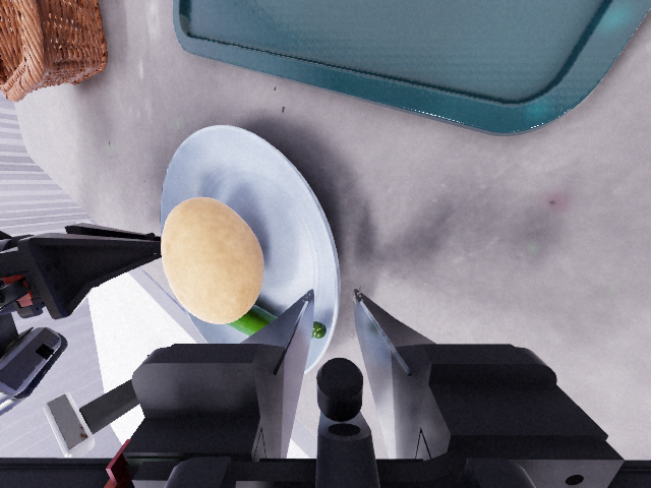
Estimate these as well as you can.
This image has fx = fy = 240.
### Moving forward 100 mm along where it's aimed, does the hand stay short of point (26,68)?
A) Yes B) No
A) Yes

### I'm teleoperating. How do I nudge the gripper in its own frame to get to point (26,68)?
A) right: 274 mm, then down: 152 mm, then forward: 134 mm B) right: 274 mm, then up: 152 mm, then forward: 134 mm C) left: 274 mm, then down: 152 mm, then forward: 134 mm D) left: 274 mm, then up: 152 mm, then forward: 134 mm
D) left: 274 mm, then up: 152 mm, then forward: 134 mm

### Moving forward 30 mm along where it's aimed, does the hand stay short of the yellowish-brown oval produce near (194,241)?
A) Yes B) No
B) No

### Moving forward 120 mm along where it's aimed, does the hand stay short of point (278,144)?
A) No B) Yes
A) No

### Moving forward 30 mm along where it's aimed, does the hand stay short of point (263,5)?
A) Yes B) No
A) Yes

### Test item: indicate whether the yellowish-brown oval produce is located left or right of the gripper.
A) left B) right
A) left

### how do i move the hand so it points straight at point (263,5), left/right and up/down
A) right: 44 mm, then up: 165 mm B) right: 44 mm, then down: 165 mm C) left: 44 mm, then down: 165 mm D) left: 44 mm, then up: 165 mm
D) left: 44 mm, then up: 165 mm

